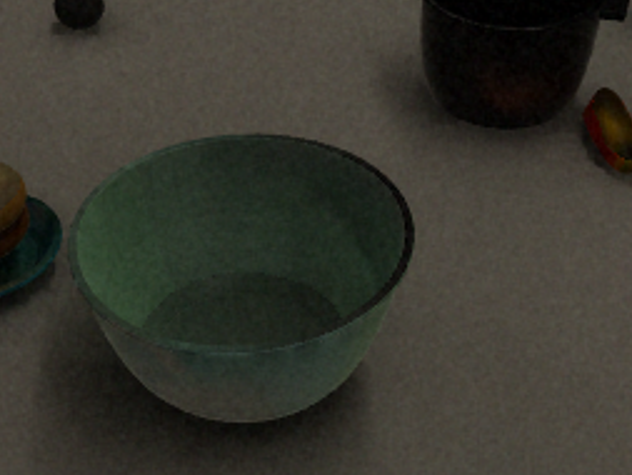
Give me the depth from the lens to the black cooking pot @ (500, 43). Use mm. It's about 709 mm away.
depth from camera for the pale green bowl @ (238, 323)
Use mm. Somewhere near 608 mm.
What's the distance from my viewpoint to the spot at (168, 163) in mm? Its depth is about 596 mm.
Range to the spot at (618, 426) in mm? The camera is 564 mm from the spot at (618, 426).
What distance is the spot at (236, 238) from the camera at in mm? It's roughly 626 mm from the lens.
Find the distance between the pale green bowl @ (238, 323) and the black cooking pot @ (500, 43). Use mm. Around 244 mm, point to point.
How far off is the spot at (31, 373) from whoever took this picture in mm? It's 580 mm away.
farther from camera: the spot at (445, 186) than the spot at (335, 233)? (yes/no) Yes
